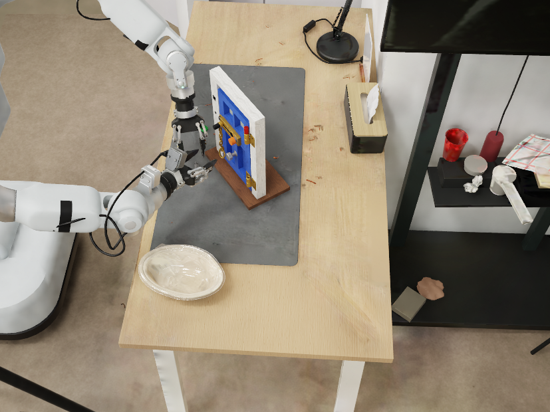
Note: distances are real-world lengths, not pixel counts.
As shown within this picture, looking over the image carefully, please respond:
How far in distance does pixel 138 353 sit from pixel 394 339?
3.040ft

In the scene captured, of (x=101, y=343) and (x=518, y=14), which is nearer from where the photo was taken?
(x=518, y=14)

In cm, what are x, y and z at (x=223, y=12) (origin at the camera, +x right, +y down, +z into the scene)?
(-18.6, -70.3, 255.4)

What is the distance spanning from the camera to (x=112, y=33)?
3633mm

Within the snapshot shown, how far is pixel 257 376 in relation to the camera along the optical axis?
8.097ft

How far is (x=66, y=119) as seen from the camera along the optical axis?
10.651 ft

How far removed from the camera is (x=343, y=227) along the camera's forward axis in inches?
77.09

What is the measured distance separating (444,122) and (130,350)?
1.362m

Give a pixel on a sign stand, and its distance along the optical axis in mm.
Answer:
(362, 70), 2331 mm

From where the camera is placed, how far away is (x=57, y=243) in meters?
2.522

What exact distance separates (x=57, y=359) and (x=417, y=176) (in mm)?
1422

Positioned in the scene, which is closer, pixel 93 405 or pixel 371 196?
pixel 371 196

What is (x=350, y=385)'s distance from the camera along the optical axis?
2059 millimetres

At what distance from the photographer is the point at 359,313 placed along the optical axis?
1.791m

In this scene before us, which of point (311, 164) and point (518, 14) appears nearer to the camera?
point (518, 14)

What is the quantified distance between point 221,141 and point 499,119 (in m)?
0.946

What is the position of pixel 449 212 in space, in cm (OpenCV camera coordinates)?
(67.1, 2.4, 269.1)

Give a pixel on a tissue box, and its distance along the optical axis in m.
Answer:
(373, 130), 2.076 m

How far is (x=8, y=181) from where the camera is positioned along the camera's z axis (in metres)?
2.671
